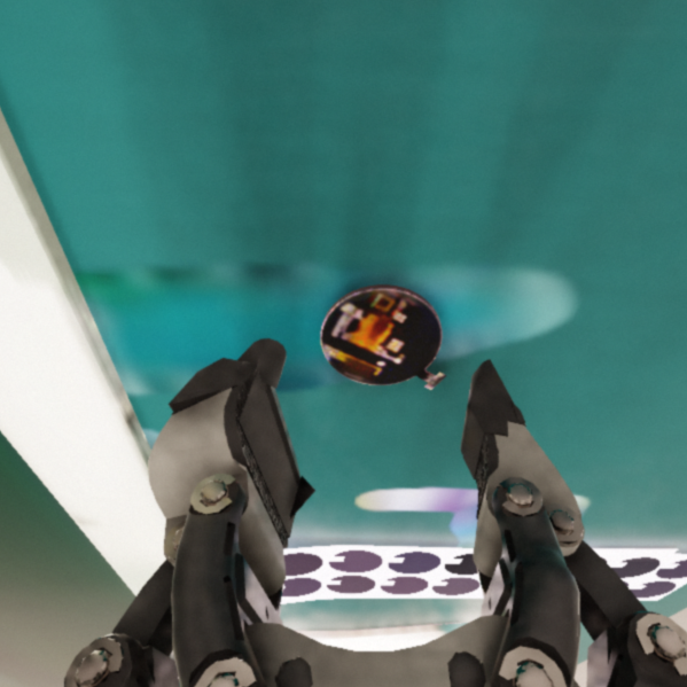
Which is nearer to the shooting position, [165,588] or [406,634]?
[165,588]

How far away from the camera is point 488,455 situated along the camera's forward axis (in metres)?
0.095

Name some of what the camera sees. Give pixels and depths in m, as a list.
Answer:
- round circuit disc (385, 332): 0.145 m

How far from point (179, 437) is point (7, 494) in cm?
22.4

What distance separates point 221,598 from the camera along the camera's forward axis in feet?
0.199

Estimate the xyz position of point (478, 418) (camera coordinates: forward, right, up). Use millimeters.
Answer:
(103, 37, -21)

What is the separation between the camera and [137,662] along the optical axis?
6.7 cm

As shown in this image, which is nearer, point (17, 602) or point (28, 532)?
point (28, 532)

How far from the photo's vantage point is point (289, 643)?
59 millimetres

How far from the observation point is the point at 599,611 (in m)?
0.068

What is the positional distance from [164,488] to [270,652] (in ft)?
0.133

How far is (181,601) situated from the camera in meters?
0.060

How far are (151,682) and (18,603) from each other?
40.3 centimetres

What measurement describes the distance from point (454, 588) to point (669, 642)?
0.284m

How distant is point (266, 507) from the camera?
0.097 metres

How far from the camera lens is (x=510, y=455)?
92 mm

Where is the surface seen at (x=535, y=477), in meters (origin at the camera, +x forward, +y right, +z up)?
(0.087, 0.045, -0.033)

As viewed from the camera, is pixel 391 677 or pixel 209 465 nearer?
pixel 391 677
